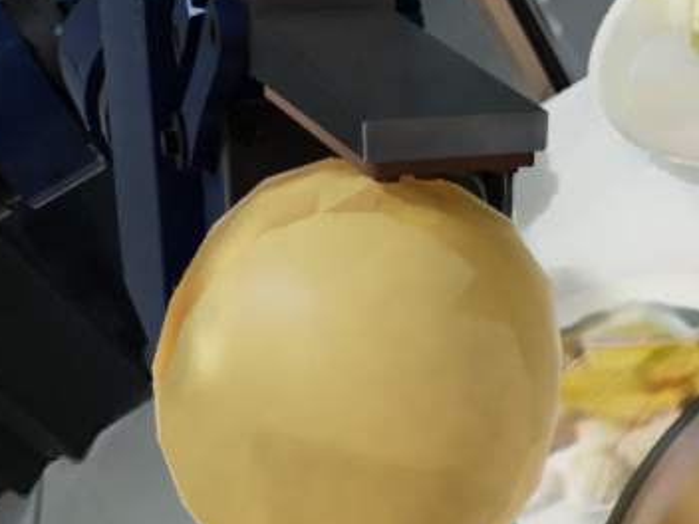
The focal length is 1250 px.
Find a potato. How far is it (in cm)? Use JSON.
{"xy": [354, 314], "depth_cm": 13.2}
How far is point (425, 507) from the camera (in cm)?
14.0
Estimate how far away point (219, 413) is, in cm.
14.0
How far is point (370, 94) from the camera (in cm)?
14.3
